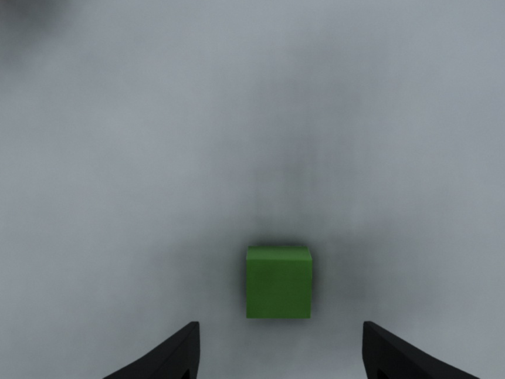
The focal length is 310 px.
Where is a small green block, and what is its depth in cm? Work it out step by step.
Pixel: (282, 275)
Edges: (246, 282), (311, 282)
Size in pixels = 311 - 246 = 65 px
True size ~ 2.9 cm
Distance from the camera = focal length * true size / size in pixels = 310 * 2.9 / 65 = 13.8 cm
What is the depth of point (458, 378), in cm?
6.7
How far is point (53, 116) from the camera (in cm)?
14.3
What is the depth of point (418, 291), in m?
0.156
